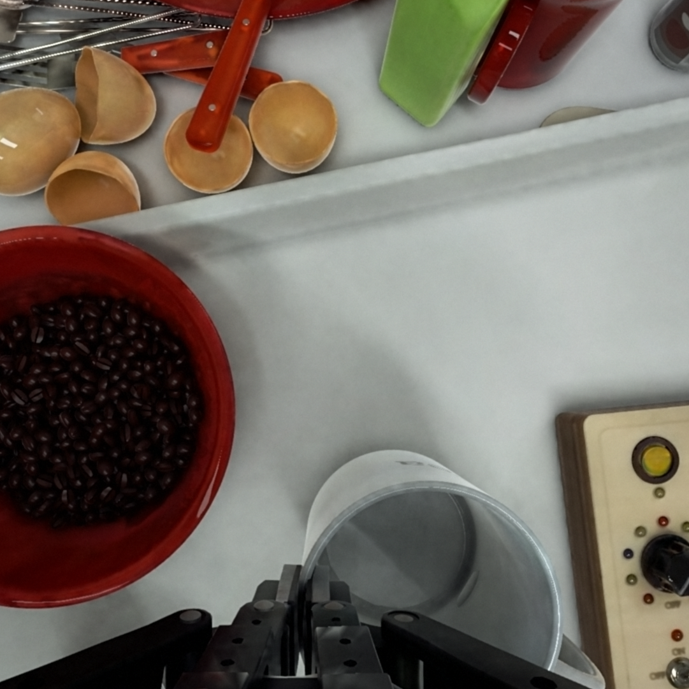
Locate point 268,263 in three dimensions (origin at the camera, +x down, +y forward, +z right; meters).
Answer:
(-0.044, 0.297, -0.042)

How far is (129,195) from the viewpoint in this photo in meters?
0.29

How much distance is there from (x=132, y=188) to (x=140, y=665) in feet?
0.73

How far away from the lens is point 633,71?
32.3cm

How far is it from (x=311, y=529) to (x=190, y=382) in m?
0.11

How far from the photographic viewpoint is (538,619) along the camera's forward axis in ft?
0.58

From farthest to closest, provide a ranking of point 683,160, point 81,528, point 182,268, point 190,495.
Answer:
point 683,160 → point 182,268 → point 81,528 → point 190,495

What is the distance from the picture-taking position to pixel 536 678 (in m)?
0.11

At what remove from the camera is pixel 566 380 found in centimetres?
30.1

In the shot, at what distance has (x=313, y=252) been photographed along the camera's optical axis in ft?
0.98

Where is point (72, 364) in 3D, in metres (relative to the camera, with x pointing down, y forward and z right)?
(0.010, 0.265, -0.135)

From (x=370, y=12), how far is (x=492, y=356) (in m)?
0.21

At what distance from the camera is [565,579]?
0.29 metres

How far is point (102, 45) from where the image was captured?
11.49 inches

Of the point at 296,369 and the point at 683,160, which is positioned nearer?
the point at 296,369

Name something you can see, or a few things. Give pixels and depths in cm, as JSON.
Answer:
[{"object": "green bottle", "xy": [444, 45], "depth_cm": 24.7}, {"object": "eggshell", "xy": [106, 117], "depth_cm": 26.6}, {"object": "red-handled knife", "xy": [217, 120], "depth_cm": 26.2}]

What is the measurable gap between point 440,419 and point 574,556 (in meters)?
0.10

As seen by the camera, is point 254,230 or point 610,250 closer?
point 254,230
